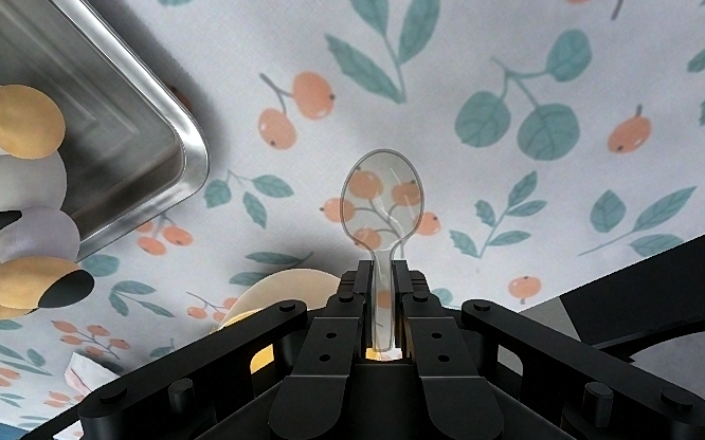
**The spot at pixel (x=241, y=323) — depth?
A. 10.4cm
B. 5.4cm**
A. 10.4cm

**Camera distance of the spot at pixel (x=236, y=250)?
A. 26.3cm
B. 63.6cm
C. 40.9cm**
A. 26.3cm

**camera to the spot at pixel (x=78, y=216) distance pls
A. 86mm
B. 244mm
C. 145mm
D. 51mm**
B. 244mm

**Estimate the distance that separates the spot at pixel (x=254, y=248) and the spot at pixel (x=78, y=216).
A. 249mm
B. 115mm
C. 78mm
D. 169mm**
B. 115mm

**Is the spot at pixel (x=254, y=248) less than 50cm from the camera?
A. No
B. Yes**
B. Yes

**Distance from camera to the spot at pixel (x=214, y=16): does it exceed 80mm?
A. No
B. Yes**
B. Yes

